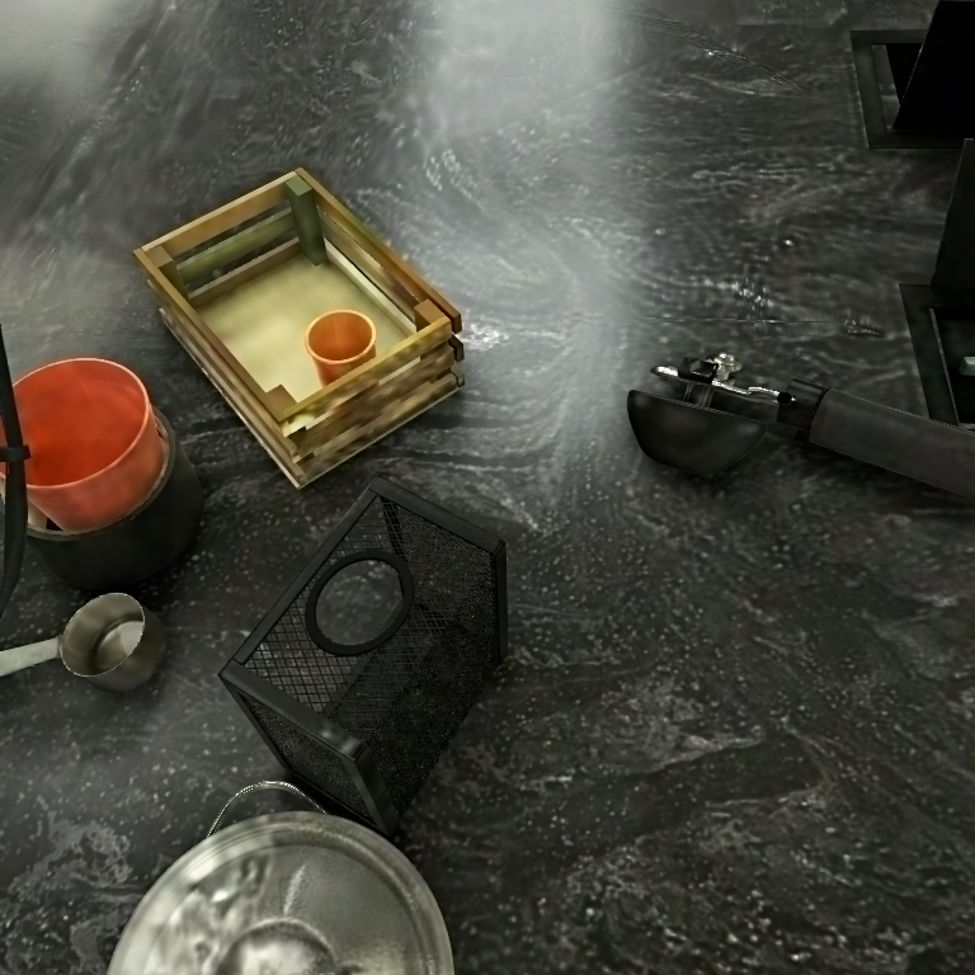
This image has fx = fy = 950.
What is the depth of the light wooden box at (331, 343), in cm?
56.3
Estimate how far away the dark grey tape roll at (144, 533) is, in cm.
45.6
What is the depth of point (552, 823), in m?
0.41
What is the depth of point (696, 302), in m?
0.58
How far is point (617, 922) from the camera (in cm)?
39.1
